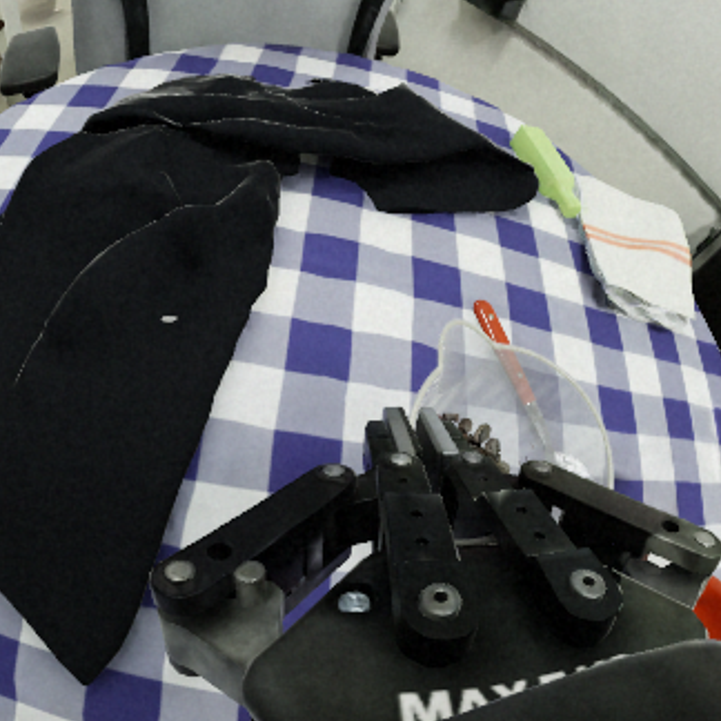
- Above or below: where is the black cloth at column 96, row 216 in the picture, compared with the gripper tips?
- Above
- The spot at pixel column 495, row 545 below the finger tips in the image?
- Yes
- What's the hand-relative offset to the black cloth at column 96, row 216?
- Left by 18.5 cm, then up by 7.8 cm, then forward by 17.1 cm
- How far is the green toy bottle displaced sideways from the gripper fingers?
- Right by 21.1 cm
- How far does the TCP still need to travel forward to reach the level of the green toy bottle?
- 32.3 cm
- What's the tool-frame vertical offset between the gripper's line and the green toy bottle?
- Up by 12.0 cm
